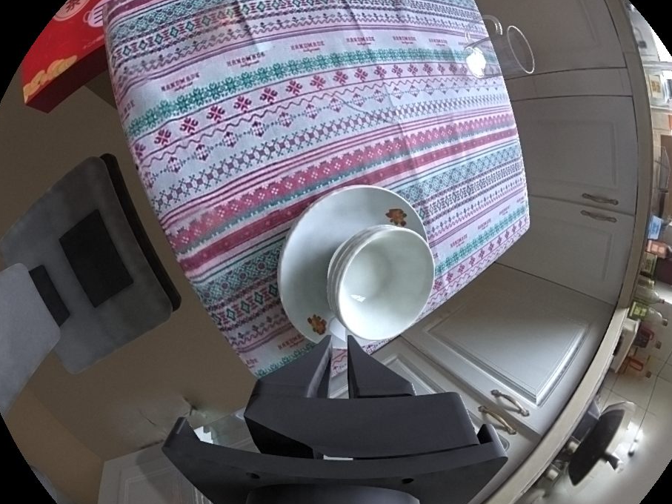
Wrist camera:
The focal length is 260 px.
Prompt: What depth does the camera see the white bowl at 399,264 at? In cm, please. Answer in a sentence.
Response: The camera is 27.1 cm from the white bowl at 399,264.

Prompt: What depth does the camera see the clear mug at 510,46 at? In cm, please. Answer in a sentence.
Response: The camera is 22.0 cm from the clear mug at 510,46.

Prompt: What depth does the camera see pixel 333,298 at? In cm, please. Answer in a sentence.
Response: The camera is 21.7 cm from pixel 333,298.

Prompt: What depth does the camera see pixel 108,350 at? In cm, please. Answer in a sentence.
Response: The camera is 48.9 cm from pixel 108,350.

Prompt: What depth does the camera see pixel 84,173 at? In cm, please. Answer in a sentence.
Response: The camera is 39.1 cm from pixel 84,173.

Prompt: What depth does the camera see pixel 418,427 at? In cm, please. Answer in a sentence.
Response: The camera is 6.1 cm from pixel 418,427.

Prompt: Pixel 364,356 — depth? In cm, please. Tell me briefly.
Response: 10.9 cm.

